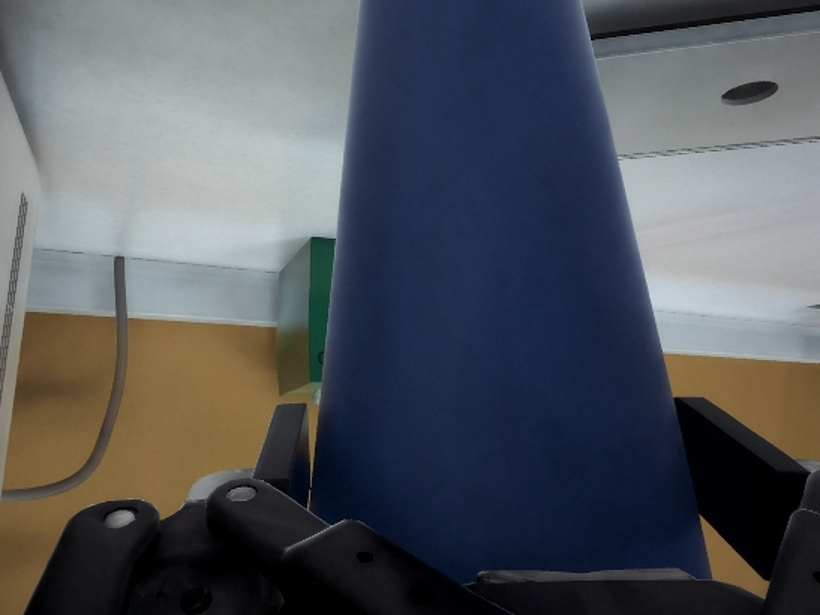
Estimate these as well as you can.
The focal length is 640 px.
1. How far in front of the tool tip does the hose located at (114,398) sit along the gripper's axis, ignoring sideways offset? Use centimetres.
The forward offset of the hose from the gripper's fingertips along the approach axis is 32.6 cm.
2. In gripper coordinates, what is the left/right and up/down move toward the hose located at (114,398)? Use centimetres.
Aligning the claw with the hose located at (114,398) in the tool frame takes 21.3 cm to the left and 13.4 cm down.
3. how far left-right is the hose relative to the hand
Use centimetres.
Seen from the wrist camera, the hose is offset from the fingertips by 21.3 cm to the left.
